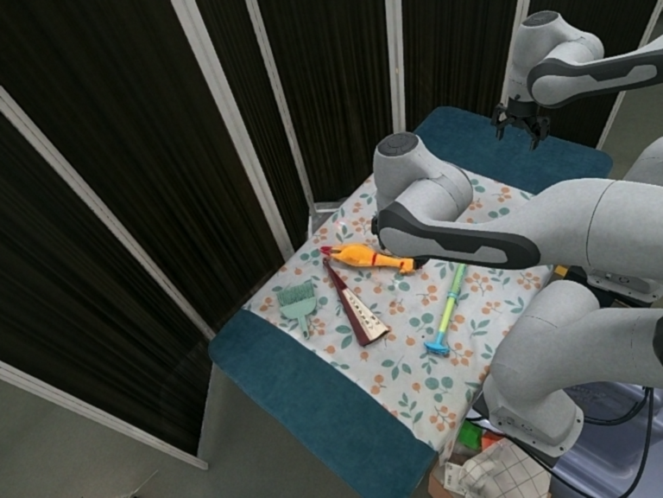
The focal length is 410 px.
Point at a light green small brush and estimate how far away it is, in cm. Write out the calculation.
Pixel: (297, 307)
Opposite edges: (285, 315), (314, 308)
Size in the image = sqrt((314 - 285)^2 + (315 - 308)^2) = 30 px
Physical size: about 9.5 cm
Distance from the camera = focal length * physical size / size in the image = 410 * 9.5 / 30 = 129.8 cm
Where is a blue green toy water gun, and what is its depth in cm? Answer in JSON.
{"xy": [452, 290], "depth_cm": 120.8}
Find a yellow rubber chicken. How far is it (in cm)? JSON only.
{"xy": [367, 257], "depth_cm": 130.1}
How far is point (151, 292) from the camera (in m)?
1.498
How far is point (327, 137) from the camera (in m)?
2.101
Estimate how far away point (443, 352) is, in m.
1.108
